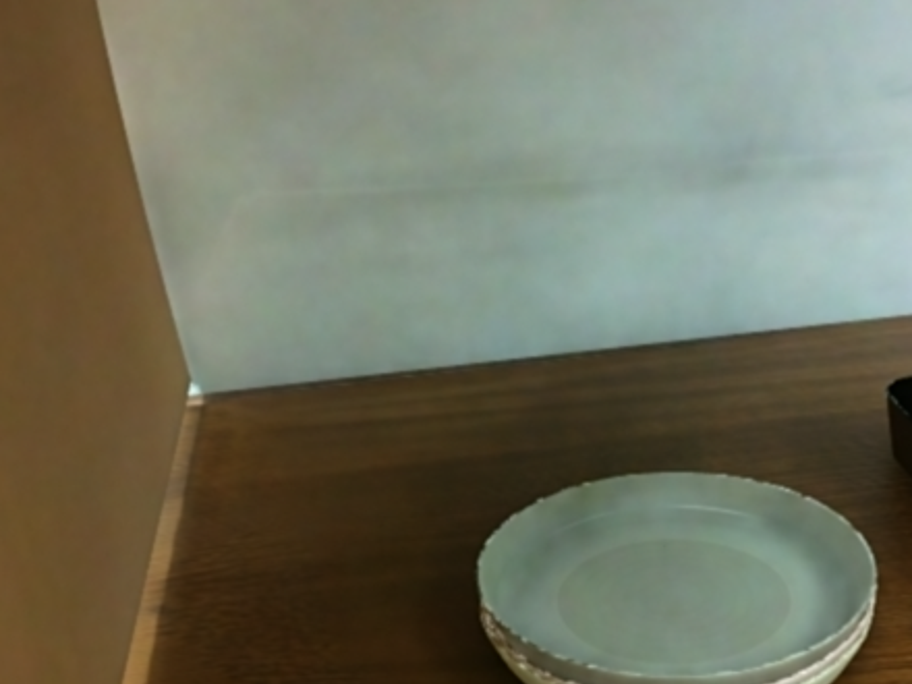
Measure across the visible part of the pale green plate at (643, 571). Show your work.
Real size ≈ 18.5 cm
Edges: (477, 585), (874, 585)
Size in the image = 874 - 477 = 397 px
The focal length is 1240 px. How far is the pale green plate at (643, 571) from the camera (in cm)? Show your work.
Distance from the camera = focal length · real size / size in the image = 1240 · 18.5 / 397 = 57.8 cm
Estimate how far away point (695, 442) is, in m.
0.77
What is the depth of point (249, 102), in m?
0.79
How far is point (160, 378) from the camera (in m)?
0.77
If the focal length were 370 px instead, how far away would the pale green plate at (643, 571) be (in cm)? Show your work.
Distance from the camera = focal length · real size / size in the image = 370 · 18.5 / 397 = 17.2 cm
